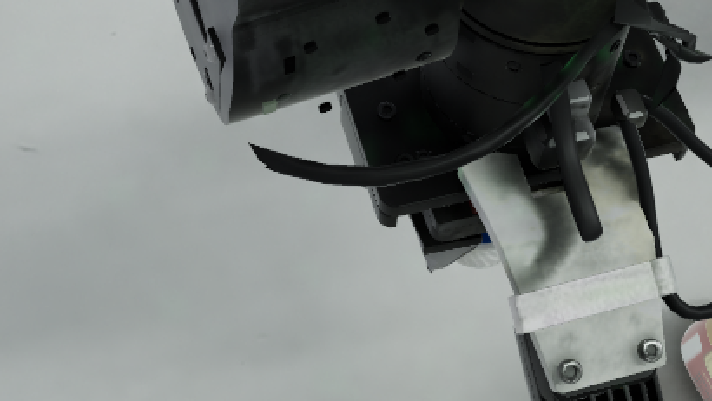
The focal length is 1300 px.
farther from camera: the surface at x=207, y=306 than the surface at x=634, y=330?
Yes
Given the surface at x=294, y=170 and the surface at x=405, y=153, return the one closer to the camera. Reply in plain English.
The surface at x=294, y=170 is closer.
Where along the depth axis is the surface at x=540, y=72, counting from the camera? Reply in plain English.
Estimated at 34.7 cm.
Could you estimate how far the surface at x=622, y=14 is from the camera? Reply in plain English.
Around 32.8 cm.
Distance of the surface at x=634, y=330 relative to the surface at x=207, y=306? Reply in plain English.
Best guess: 30.7 cm.
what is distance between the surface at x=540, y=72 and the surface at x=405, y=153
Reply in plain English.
5.8 cm or so.
